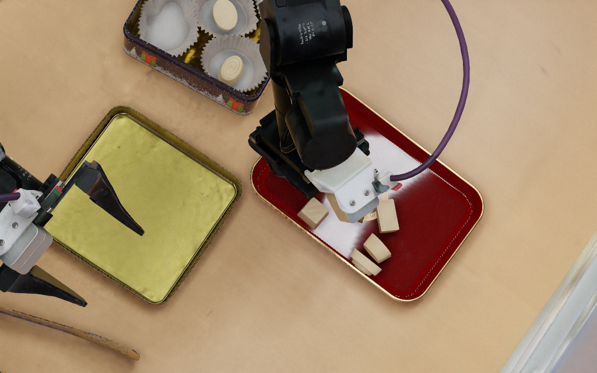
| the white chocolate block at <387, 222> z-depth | 1.73 m. |
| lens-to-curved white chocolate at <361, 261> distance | 1.70 m. |
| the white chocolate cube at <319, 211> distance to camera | 1.72 m. |
